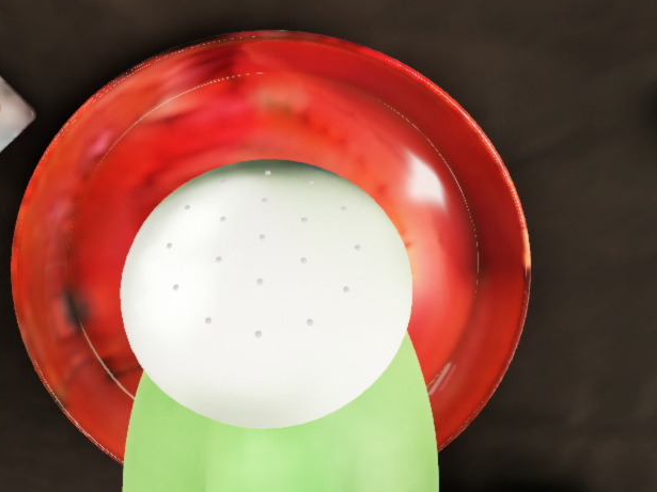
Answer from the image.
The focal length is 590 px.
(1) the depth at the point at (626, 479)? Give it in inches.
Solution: It's 11.7 inches away.
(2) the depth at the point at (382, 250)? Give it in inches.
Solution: It's 2.8 inches away.
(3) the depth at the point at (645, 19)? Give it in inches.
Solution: It's 8.9 inches away.
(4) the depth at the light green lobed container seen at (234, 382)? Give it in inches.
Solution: It's 2.5 inches away.
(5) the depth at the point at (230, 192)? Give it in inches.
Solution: It's 2.8 inches away.
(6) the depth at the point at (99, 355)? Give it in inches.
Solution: It's 9.8 inches away.
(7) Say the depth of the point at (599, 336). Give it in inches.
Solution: The camera is 10.6 inches from the point at (599, 336).
